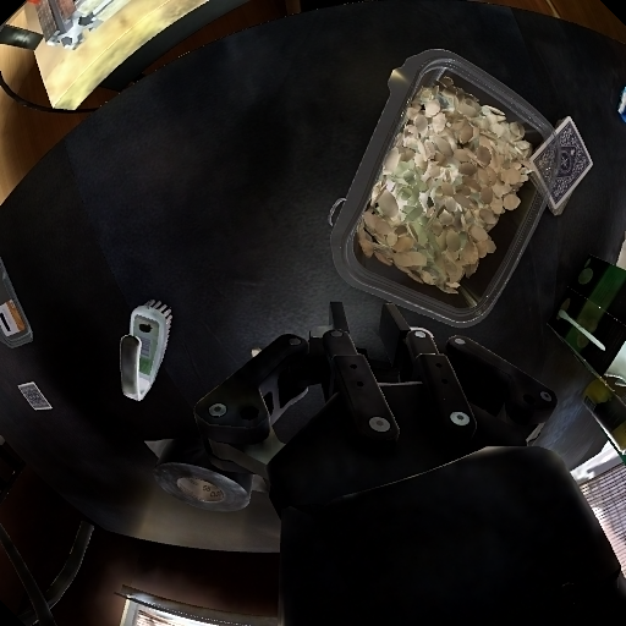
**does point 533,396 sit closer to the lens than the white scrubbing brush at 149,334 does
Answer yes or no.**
yes

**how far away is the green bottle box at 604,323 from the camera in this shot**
0.200 m

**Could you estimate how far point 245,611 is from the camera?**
0.762 m

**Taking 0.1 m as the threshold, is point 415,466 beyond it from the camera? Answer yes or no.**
no

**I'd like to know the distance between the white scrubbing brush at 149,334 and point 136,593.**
1.745 m

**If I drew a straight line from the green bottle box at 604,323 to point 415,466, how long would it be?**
0.314 m

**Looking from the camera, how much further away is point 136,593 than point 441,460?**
0.753 m

